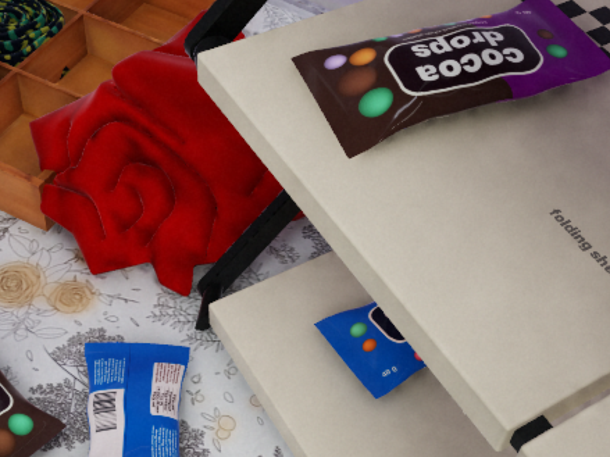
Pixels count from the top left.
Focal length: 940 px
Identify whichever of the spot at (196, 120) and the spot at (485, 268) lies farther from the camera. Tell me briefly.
The farther one is the spot at (196, 120).

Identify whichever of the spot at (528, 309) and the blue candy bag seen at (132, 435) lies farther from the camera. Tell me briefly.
The farther one is the blue candy bag seen at (132, 435).

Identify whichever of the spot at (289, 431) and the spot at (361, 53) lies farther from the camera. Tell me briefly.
The farther one is the spot at (289, 431).

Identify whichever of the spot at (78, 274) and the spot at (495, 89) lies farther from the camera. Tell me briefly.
The farther one is the spot at (78, 274).

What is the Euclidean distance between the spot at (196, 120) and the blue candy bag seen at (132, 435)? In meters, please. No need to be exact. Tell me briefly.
0.21 meters

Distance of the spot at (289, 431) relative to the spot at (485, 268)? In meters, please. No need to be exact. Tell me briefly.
Straight line: 0.22 meters.

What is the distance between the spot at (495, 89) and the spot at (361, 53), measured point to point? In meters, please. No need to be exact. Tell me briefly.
Roughly 0.06 meters in a straight line.

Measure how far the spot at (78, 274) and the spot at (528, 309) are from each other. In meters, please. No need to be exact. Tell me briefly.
Close to 0.38 meters.

